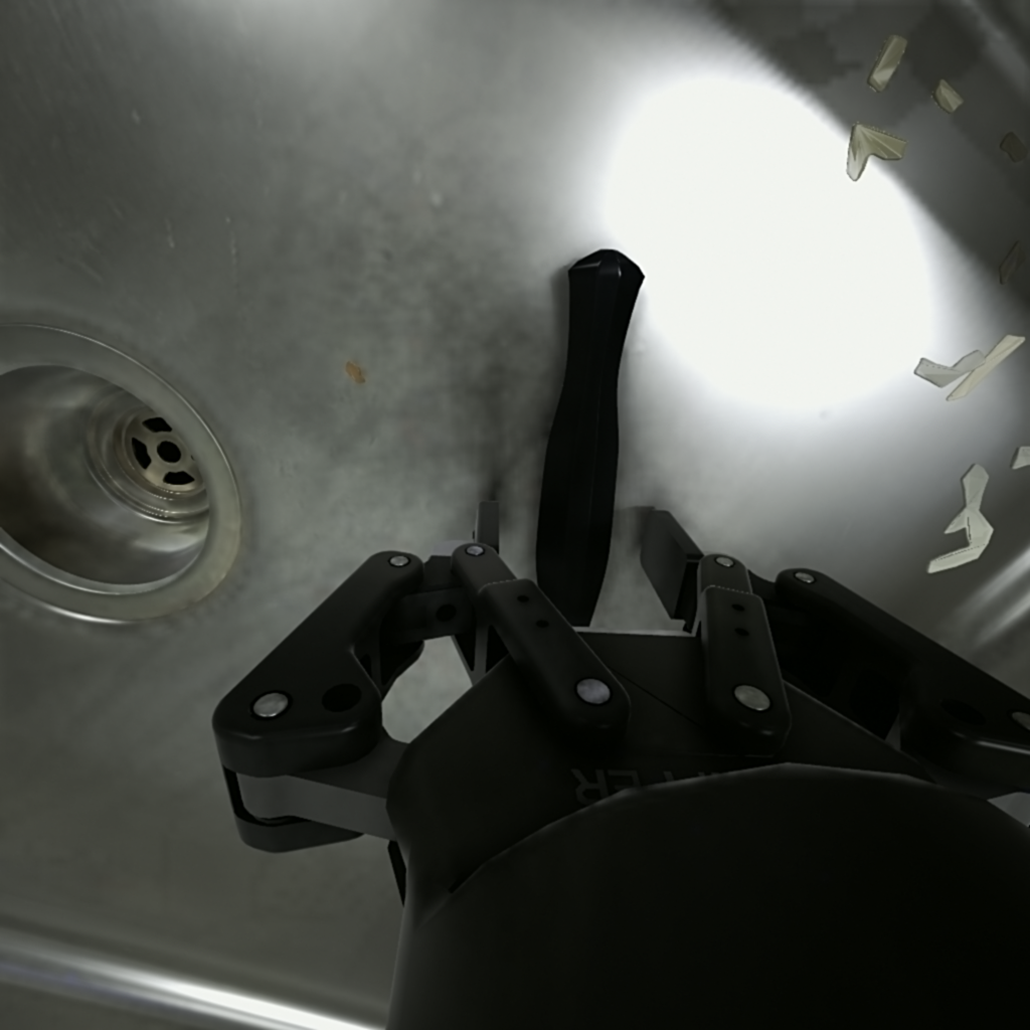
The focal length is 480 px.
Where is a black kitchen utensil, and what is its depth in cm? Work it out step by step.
Pixel: (571, 480)
Endpoints: (550, 432), (618, 441)
Size in pixels = sqrt((618 - 550)^2 + (441 - 432)^2) = 69 px
Physical size: about 2.3 cm
Depth = focal length * physical size / size in pixels = 480 * 2.3 / 69 = 16.0 cm
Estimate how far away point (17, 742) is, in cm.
21.1
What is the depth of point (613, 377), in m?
0.147
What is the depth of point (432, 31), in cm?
11.8
